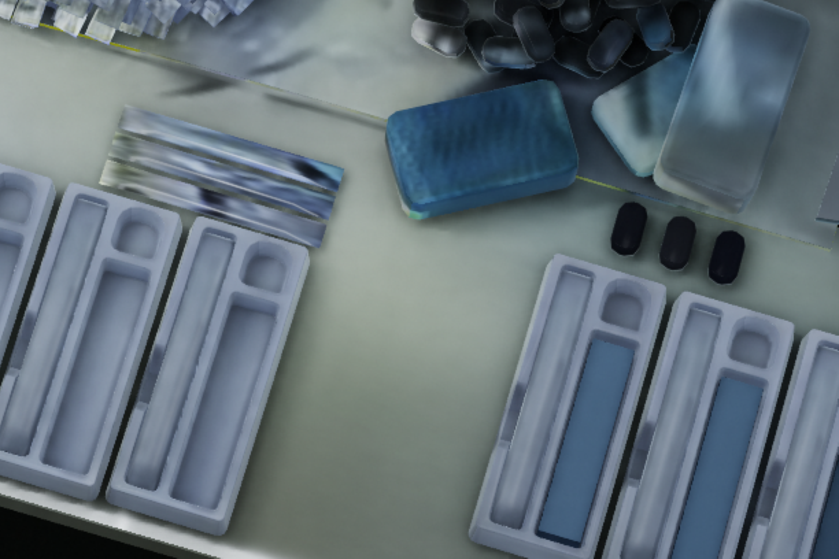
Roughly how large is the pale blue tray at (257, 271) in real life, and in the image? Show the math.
True span ≈ 24.4 cm
Opposite edges: (163, 520), (253, 231)
Span in the image = sqrt((253 - 163)^2 + (520 - 231)^2) = 303 px
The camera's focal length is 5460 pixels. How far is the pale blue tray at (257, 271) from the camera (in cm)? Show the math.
Distance from the camera = focal length * true span / span in the image = 5460 * 24.4 / 303 = 439.7 cm
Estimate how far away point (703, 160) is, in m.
4.278
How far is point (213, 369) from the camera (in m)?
4.263
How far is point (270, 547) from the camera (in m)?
4.212
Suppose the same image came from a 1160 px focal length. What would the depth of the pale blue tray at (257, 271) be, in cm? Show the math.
Distance from the camera = focal length * true span / span in the image = 1160 * 24.4 / 303 = 93.4 cm
